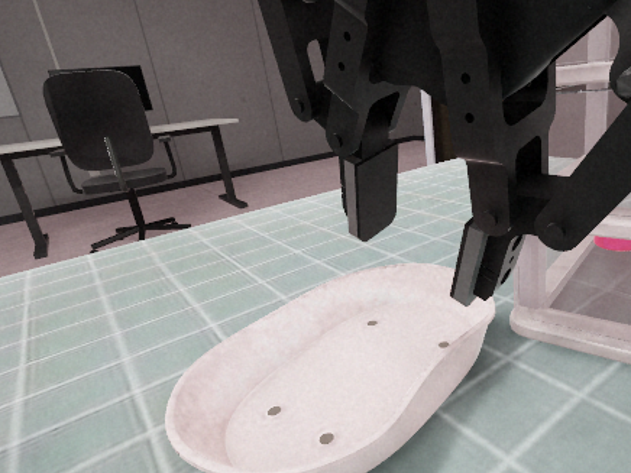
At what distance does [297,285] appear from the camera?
1.071 feet

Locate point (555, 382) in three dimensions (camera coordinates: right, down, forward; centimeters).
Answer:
(10.5, 6.5, 17.3)

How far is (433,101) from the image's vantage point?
875mm

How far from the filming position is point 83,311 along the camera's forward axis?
0.35 meters

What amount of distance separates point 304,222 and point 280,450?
12.88 inches

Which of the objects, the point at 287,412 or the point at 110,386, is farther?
the point at 110,386

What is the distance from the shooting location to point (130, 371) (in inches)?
10.26

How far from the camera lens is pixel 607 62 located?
14.3 centimetres

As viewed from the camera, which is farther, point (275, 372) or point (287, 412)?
point (275, 372)

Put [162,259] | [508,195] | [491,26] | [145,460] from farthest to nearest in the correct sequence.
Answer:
[162,259]
[145,460]
[508,195]
[491,26]

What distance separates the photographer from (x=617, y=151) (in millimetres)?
77

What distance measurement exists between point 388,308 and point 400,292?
1.3 centimetres

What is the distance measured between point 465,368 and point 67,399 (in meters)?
0.20

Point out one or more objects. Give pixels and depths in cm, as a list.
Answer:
- oval soap dish [349, 349]: 22.7 cm

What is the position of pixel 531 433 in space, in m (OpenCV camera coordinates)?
(0.083, 0.076, 0.152)

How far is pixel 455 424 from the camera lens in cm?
16.6

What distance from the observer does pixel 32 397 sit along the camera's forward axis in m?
0.26

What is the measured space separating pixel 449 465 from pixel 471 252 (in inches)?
3.18
